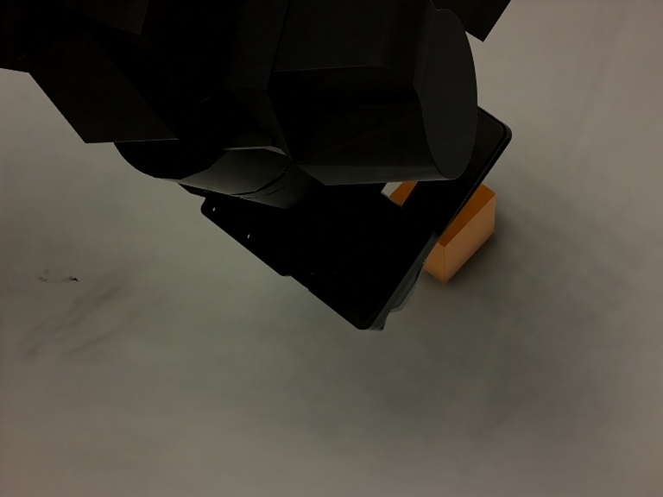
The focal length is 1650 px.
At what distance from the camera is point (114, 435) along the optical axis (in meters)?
0.813

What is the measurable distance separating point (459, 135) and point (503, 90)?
342mm

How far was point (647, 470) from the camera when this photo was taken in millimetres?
787

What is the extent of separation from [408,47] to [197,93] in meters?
0.072

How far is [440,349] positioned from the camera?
824mm

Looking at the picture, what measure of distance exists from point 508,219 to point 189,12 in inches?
14.42

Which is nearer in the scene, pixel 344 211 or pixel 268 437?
pixel 344 211

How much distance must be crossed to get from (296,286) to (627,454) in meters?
0.187

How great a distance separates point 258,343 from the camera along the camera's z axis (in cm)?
83.2

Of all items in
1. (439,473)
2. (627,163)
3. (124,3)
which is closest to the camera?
(124,3)

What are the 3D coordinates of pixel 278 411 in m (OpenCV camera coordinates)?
(-0.026, 0.080, 0.814)

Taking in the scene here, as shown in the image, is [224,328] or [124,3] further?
[224,328]

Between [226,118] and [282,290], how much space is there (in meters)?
0.297

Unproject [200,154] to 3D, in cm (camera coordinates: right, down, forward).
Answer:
(-4.5, -3.2, 56.4)

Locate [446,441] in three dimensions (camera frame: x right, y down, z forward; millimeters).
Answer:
(56, 94, 800)

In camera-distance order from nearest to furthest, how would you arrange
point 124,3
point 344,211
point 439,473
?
point 124,3, point 344,211, point 439,473

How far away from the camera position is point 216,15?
1.804ft

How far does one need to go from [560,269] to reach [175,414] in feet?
0.683

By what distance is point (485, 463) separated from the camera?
0.794 meters

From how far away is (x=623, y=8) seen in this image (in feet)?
3.004

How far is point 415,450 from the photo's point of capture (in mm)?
799

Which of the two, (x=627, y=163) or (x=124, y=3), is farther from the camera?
(x=627, y=163)

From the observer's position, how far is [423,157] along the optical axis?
0.537 metres
